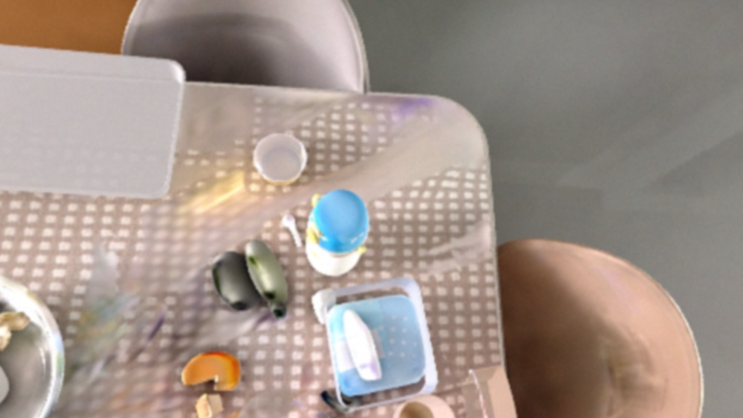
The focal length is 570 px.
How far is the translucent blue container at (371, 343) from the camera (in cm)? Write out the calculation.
Physical size ≈ 13.5 cm
Endpoints: (330, 352), (428, 333)
Size in pixels = √((428 − 330)² + (352 − 333)²) = 100 px
Depth = focal length × physical size / size in pixels = 570 × 13.5 / 100 = 77.0 cm
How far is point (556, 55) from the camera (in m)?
1.927
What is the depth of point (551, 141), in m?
1.819
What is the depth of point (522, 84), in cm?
186.9
